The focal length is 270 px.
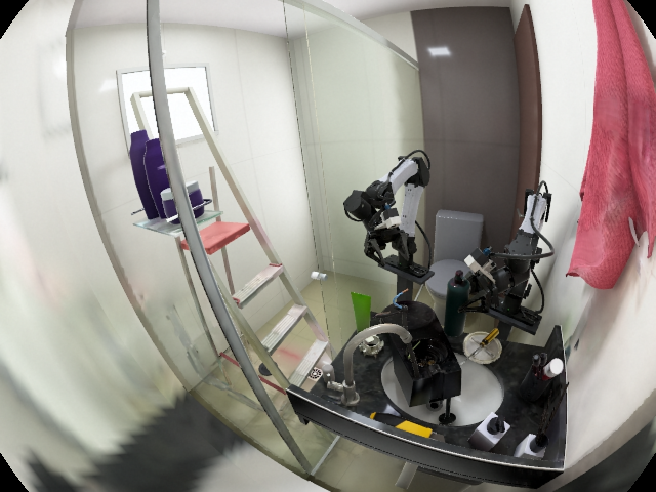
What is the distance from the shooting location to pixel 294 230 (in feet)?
8.018

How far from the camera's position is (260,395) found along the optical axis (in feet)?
2.167

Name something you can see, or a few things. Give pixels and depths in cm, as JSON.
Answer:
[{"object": "pink hanging towel", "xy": [615, 201], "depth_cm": 23.0}, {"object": "gooseneck tap spout", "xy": [349, 365], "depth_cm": 49.6}, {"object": "glass shower door", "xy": [310, 169], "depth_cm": 71.0}, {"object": "dark green bottle", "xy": [451, 317], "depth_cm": 58.9}, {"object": "white square soap dispenser", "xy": [483, 443], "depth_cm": 36.1}]

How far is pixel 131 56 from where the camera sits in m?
0.922

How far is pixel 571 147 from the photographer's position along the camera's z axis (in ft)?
1.767

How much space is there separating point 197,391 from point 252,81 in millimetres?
2346

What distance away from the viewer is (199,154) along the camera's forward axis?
1.489 metres

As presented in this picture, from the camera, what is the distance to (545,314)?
26.56 inches

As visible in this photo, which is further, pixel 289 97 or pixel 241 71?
pixel 289 97

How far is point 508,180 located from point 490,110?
20.86 inches

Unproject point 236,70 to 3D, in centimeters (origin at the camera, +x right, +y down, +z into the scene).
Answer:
(-66.0, -126.4, 155.5)

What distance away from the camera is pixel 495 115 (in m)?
1.457

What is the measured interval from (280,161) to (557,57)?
201.8cm

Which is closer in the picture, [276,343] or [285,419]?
[276,343]

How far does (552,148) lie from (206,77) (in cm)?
192.3

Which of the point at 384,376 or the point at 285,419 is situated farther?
the point at 285,419

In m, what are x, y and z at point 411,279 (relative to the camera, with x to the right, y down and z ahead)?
(0.320, 0.128, 0.984)

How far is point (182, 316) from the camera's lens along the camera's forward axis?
1.543 meters
